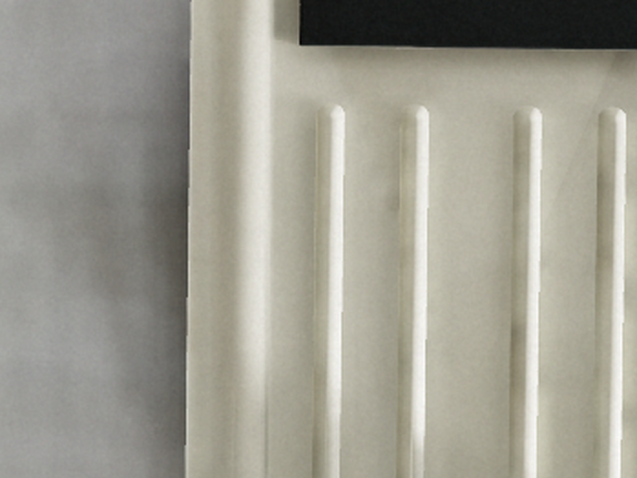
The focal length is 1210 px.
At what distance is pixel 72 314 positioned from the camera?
14.7 centimetres

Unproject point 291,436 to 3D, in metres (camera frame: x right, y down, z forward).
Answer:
(-0.002, 0.018, 0.109)

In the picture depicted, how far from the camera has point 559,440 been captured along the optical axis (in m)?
0.109

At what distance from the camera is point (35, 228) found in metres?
0.146

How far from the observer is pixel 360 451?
0.359 ft

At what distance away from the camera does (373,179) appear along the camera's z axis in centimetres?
10.8

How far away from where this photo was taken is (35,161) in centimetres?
14.6

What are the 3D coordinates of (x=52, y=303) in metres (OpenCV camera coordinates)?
(-0.032, 0.008, 0.147)

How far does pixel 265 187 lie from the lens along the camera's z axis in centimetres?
10.7

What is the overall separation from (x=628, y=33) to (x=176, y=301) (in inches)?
2.60

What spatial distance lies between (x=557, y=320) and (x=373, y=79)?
0.027 meters

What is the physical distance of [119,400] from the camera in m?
0.148

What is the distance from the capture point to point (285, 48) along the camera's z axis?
0.107m

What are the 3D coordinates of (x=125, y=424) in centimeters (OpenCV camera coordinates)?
(-2.3, 2.2, 14.8)
